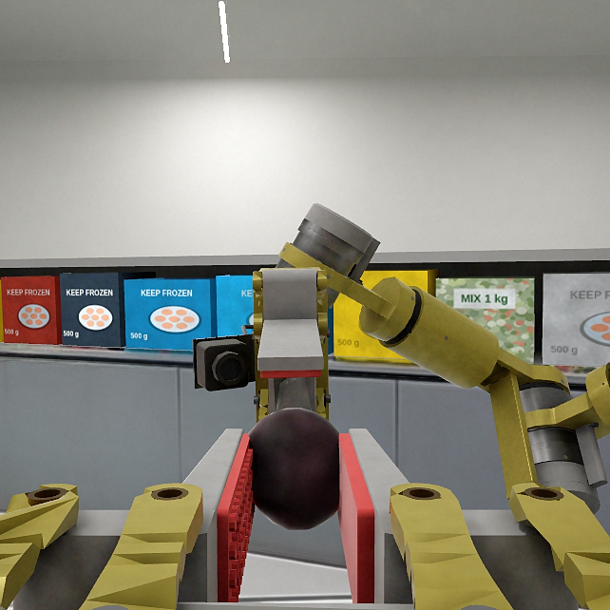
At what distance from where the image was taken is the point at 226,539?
0.112 meters

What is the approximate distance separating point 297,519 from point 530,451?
1.665 feet

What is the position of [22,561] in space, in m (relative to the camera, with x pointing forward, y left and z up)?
(0.081, 0.036, -0.032)

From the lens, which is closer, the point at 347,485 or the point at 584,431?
the point at 347,485

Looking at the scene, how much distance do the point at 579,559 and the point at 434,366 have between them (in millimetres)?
555

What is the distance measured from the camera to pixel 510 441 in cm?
62.7

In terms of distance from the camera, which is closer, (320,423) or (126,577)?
(126,577)

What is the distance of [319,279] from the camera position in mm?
284

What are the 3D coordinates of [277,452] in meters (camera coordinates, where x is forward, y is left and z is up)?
(0.156, 0.007, -0.036)

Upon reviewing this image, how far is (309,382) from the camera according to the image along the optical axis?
319 mm

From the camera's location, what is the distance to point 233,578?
0.114m

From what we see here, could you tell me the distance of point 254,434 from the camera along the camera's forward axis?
161 millimetres

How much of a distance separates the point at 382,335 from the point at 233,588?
494 millimetres

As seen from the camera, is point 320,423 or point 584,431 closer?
point 320,423

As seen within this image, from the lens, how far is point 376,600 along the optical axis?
11.0 cm

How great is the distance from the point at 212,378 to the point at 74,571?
23.7 centimetres

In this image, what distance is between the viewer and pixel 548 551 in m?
0.100
